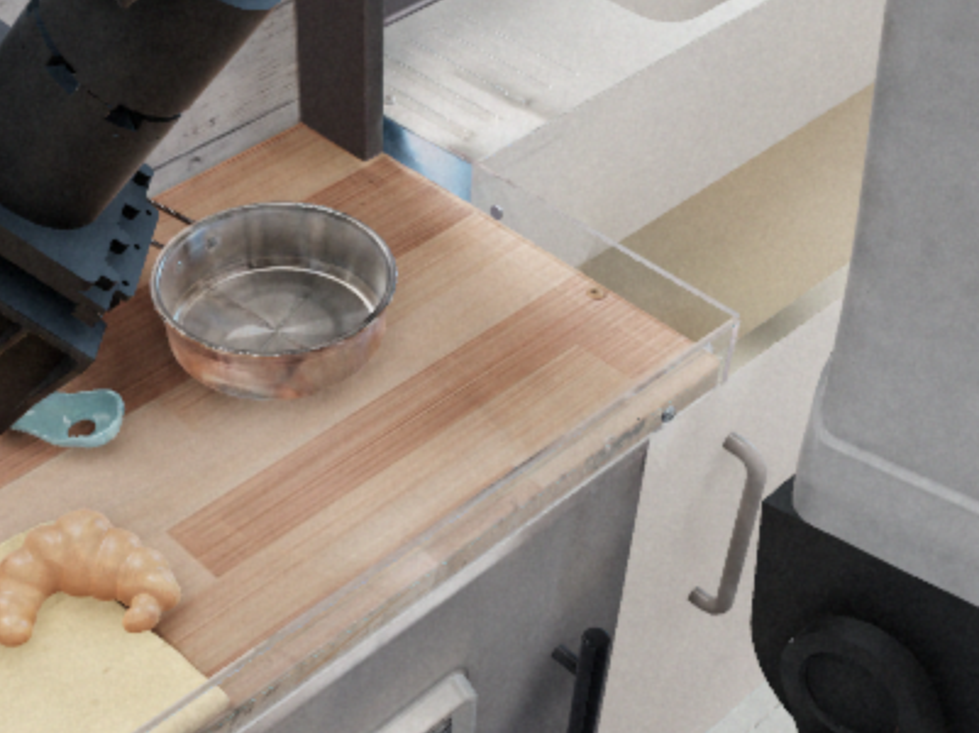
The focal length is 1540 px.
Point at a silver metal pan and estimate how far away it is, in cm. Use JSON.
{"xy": [296, 316], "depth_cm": 63.4}
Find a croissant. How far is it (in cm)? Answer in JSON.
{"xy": [106, 550], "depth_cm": 52.0}
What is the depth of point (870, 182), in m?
0.283
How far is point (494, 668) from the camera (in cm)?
67.7
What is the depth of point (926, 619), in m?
0.318
